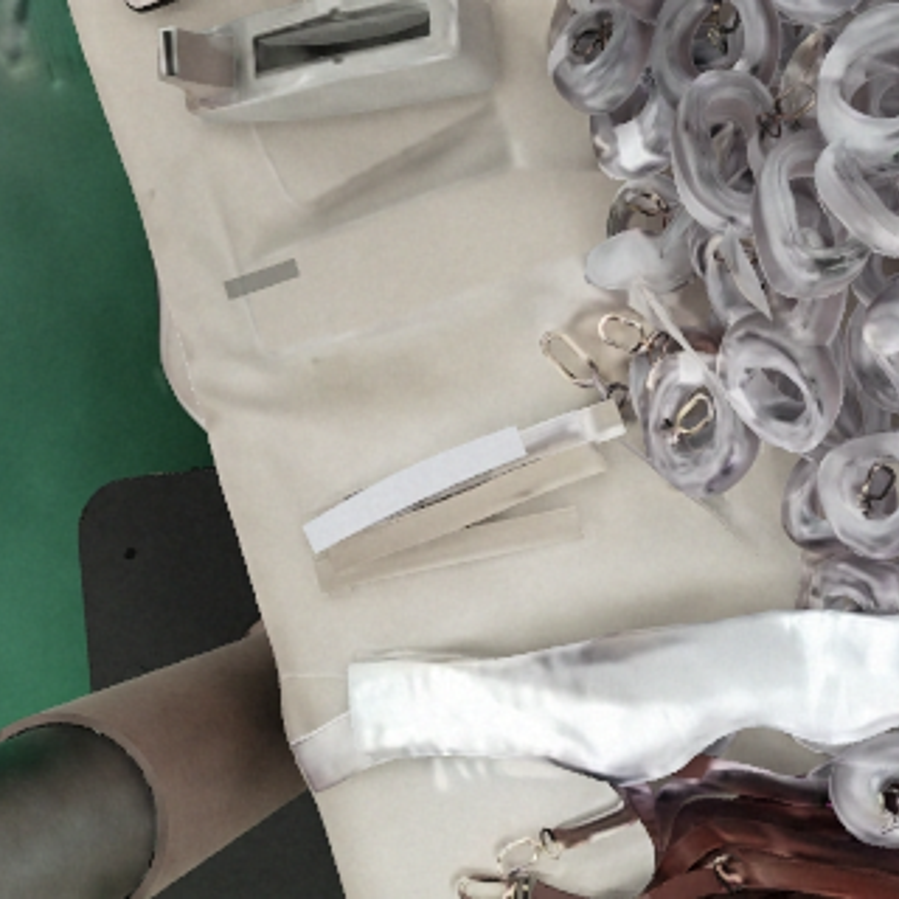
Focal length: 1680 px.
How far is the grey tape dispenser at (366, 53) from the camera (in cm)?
114.3
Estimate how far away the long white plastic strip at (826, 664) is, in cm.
113.7
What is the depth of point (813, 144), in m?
0.989
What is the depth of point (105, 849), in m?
1.088
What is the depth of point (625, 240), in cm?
114.9
